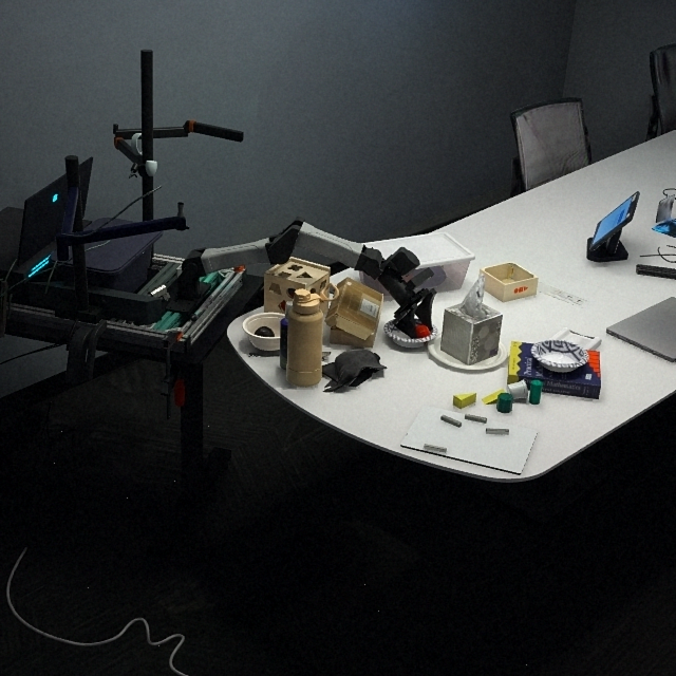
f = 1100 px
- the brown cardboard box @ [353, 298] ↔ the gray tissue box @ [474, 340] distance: 0.40 m
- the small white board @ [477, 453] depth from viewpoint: 2.62 m
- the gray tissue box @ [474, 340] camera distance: 2.97 m
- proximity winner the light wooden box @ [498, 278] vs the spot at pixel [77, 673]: the spot at pixel [77, 673]
